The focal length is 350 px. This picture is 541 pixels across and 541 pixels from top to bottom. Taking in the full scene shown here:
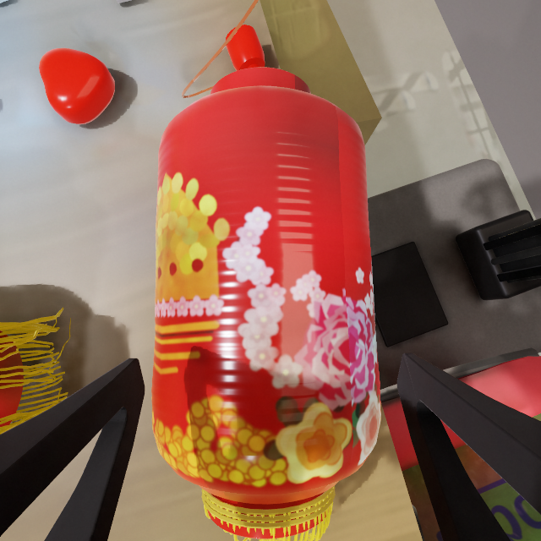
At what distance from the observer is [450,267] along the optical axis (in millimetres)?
804

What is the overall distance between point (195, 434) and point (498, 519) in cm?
42.0

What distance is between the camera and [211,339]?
0.428 feet

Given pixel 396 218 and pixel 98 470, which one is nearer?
pixel 98 470

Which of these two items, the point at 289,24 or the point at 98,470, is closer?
the point at 98,470

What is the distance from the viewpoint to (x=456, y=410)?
0.082m

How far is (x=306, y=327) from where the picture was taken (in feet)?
0.427

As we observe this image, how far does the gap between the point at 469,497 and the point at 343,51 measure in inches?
35.73

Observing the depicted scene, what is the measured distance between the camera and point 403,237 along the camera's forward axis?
81.1cm

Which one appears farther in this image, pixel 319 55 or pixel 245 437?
pixel 319 55

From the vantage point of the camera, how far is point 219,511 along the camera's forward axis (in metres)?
0.148

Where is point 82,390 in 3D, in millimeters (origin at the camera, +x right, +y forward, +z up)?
(-46, 87, -30)

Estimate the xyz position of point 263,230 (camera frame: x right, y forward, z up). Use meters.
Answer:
(-0.003, 0.132, 0.015)

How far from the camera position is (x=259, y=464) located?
0.401 ft

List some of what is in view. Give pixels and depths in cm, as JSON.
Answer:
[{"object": "red lantern", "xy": [285, 378], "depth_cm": 12.6}]

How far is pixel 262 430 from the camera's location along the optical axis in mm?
123

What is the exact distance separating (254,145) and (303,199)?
2.8 centimetres

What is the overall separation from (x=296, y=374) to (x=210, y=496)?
0.074m
